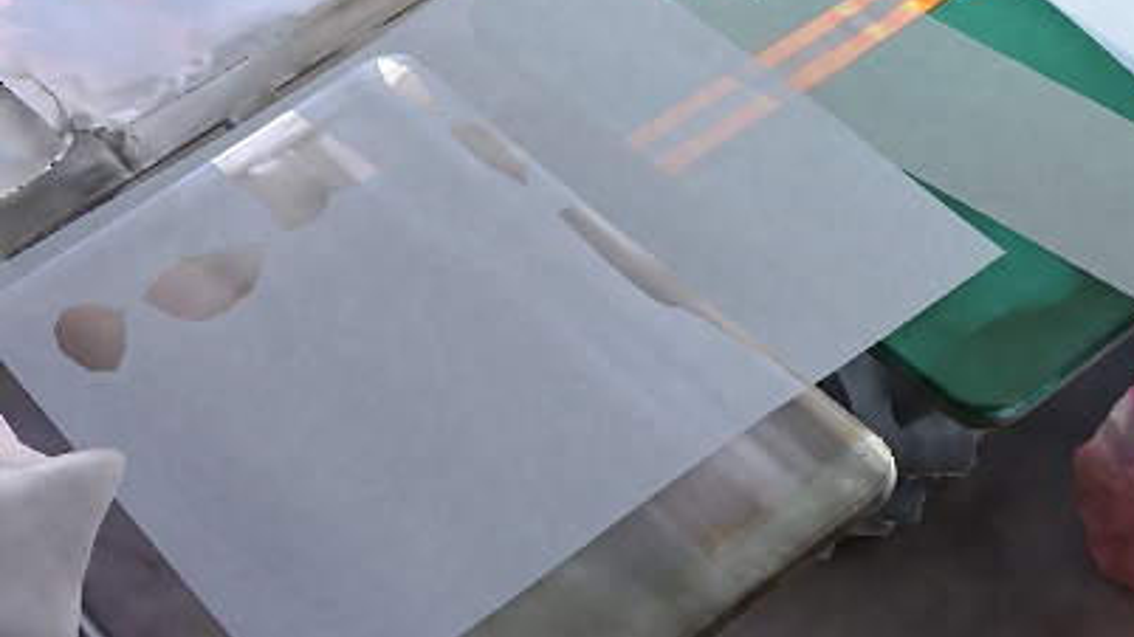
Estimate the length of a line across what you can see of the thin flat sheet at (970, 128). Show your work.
Real span ≈ 9.5 cm
Edge pixels: (938, 188), (1009, 57)
Span in the image = √((1009 − 938)² + (188 − 57)²) = 149 px
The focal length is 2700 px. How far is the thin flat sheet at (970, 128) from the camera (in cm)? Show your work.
Distance = focal length × real span / span in the image = 2700 × 9.5 / 149 = 172.1 cm
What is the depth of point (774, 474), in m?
1.535
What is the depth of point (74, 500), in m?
1.342
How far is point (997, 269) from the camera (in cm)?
162.5
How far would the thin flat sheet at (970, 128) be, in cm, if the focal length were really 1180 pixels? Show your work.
Distance = focal length × real span / span in the image = 1180 × 9.5 / 149 = 75.2 cm
